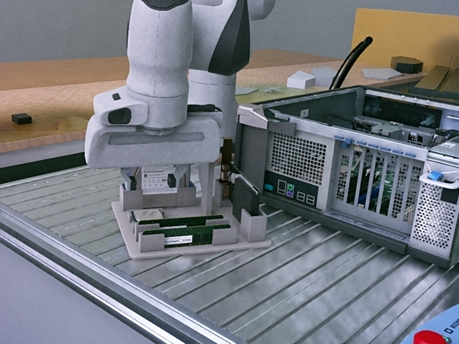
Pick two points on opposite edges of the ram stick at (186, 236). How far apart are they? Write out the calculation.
Real size ≈ 3.1 cm
Edges: (186, 226), (187, 246)
Size in the image = √((187 − 186)² + (246 − 226)²) = 20 px
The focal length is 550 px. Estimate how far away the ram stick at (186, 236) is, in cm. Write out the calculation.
Depth = focal length × real size / size in the image = 550 × 3.1 / 20 = 85.2 cm
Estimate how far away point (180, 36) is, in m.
0.716
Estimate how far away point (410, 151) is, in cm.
82.1
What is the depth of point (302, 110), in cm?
115.1
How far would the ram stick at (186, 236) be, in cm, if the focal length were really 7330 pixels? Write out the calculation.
Depth = focal length × real size / size in the image = 7330 × 3.1 / 20 = 1136.2 cm
